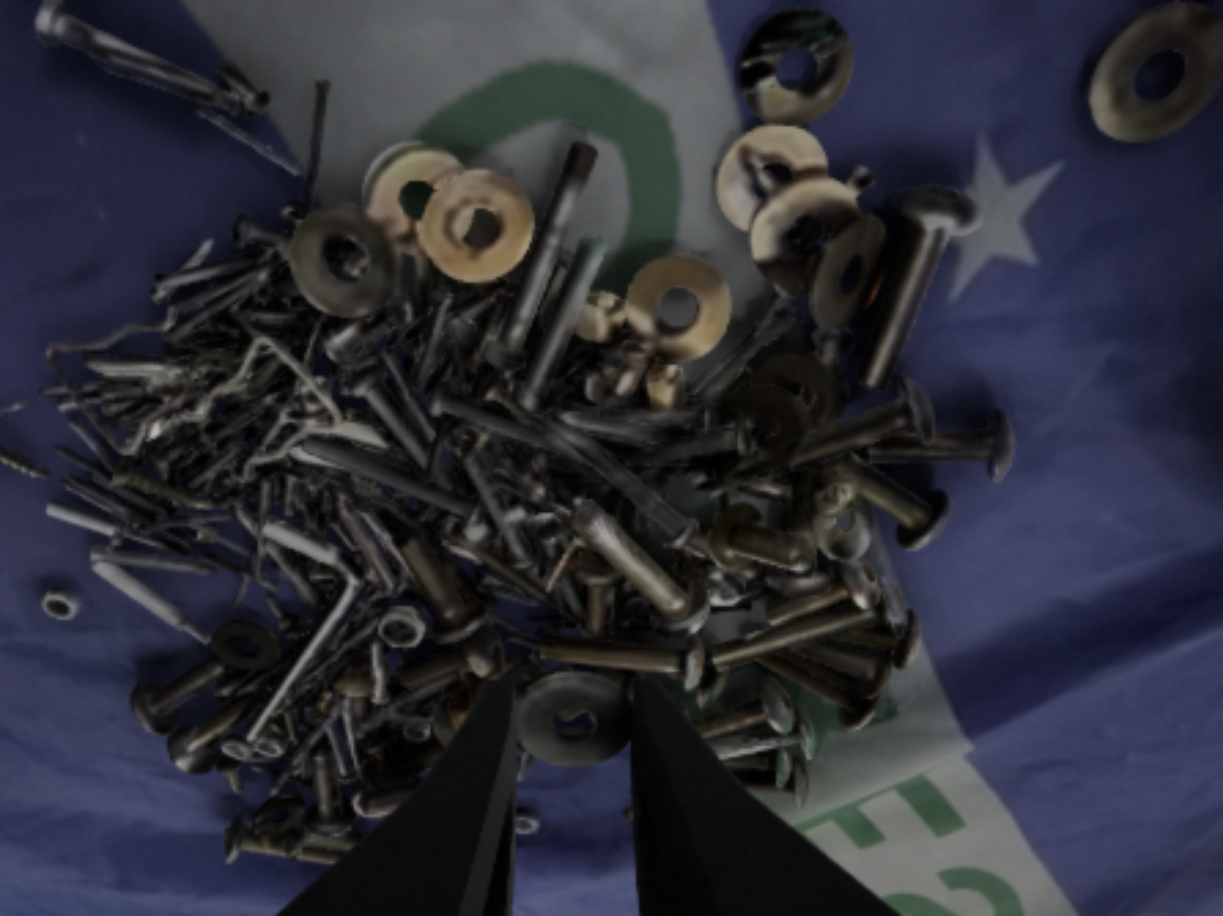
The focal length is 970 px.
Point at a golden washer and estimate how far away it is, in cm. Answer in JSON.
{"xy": [703, 278], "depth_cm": 14.7}
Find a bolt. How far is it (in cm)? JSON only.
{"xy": [681, 610], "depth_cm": 17.9}
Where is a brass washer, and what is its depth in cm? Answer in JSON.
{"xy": [1150, 37], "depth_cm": 12.7}
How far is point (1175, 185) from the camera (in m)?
0.142
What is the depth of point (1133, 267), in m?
0.149
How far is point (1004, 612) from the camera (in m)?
0.195
